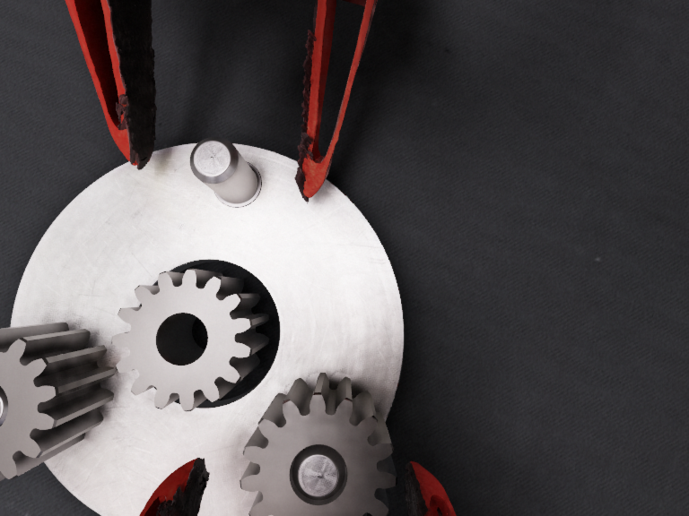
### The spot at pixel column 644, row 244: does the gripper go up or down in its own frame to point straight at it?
Up.

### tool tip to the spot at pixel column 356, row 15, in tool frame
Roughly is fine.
Right 1cm, up 13cm, forward 10cm.

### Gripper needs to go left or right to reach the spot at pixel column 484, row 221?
Right.

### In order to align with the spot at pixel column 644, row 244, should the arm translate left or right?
Right.

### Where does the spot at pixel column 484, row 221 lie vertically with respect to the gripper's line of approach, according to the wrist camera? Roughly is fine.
Up 6cm.

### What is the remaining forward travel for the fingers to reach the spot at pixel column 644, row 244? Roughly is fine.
Approximately 6cm.

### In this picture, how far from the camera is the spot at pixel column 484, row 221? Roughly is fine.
Approximately 14cm.

